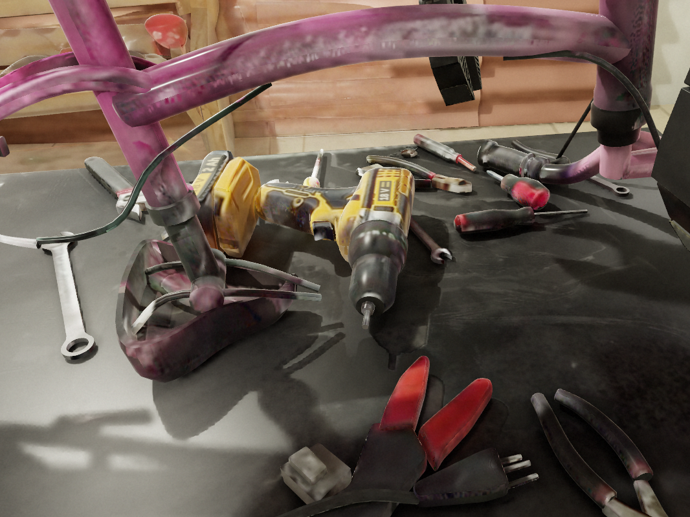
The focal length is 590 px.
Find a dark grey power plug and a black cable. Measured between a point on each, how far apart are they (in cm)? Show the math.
Dark grey power plug: pixel (471, 476), depth: about 36.5 cm
Black cable: pixel (401, 496), depth: about 35.9 cm
Offset across the image: about 4.4 cm
Depth offset = 36.5 - 35.9 = 0.6 cm
Straight-line distance = sqrt(offset across the image^2 + depth offset^2) = sqrt(4.4^2 + 0.6^2) = 4.4 cm
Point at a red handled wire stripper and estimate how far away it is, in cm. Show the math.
Position in the image: (395, 455)
Opposite edges: (381, 419), (445, 457)
Apparent size = sqrt((445 - 381)^2 + (457 - 419)^2) = 74 px
True size: about 4.9 cm
Distance = focal length * true size / apparent size = 590 * 4.9 / 74 = 39.1 cm
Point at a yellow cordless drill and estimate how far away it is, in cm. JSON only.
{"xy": [371, 224], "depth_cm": 52.9}
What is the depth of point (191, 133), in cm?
40.0
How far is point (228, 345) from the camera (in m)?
0.499
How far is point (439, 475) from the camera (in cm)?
36.7
